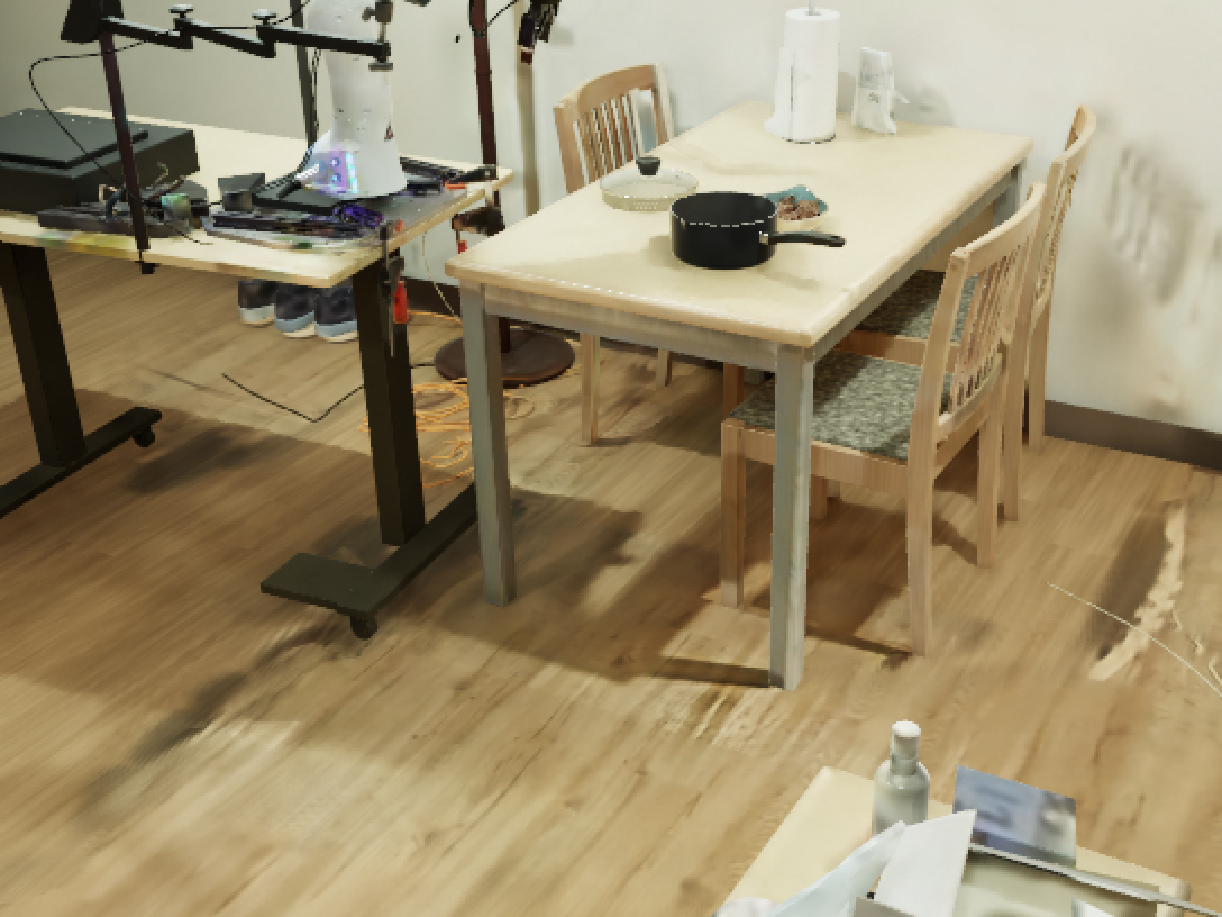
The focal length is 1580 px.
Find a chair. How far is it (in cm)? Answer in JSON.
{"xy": [892, 432], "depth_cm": 310.2}
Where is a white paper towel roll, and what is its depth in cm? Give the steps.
Position in the image: (812, 91)
Endpoints: (777, 72), (837, 76)
Span in pixels = sqrt((837 - 777)^2 + (76 - 72)^2) = 60 px
Actual span ≈ 13.9 cm
Depth = focal length * actual span / span in pixels = 1580 * 13.9 / 60 = 366.0 cm
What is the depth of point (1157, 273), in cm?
376.5
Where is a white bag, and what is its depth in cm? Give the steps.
Position in the image: (870, 100)
Endpoints: (876, 132), (886, 52)
Span in pixels = sqrt((886 - 876)^2 + (132 - 52)^2) = 81 px
Actual span ≈ 18.7 cm
Depth = focal length * actual span / span in pixels = 1580 * 18.7 / 81 = 364.8 cm
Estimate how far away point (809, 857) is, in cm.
202.1
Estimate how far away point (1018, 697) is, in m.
3.070
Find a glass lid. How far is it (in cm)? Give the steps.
Position in the image: (632, 180)
Endpoints: (600, 183), (698, 183)
Span in pixels = 698 - 600 = 98 px
Actual span ≈ 20.5 cm
Depth = focal length * actual span / span in pixels = 1580 * 20.5 / 98 = 330.5 cm
